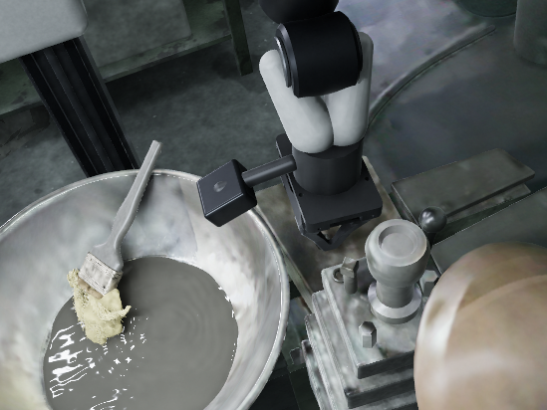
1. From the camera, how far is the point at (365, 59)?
Roughly 466 millimeters.
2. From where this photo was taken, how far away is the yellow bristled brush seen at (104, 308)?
Roughly 608 millimeters.
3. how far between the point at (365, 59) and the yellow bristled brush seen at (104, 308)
Roughly 343 millimeters.
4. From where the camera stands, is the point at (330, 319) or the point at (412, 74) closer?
The point at (330, 319).
